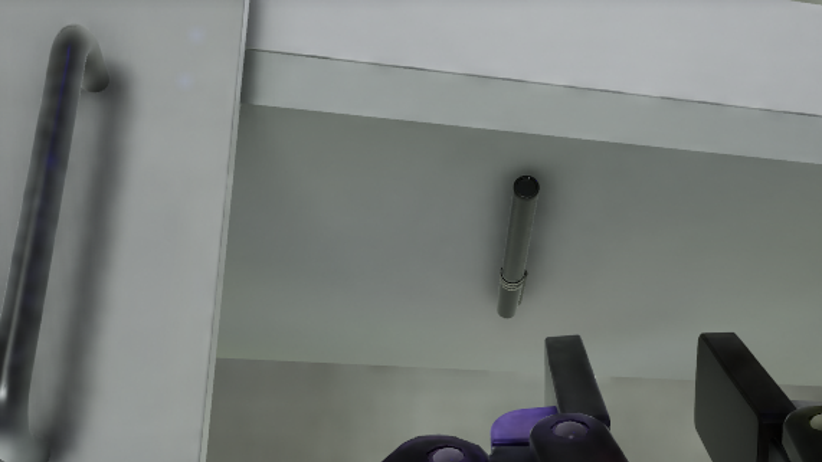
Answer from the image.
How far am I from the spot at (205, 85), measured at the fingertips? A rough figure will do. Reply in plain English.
From the fingertips, the distance to the spot at (205, 85) comes to 15cm.
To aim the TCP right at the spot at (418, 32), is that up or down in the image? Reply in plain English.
To aim directly at the spot at (418, 32), the end effector must shift, in its own camera frame, up.
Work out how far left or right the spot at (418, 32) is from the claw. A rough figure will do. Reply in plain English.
Relative to the jaws, the side-to-side position of the spot at (418, 32) is 5cm left.
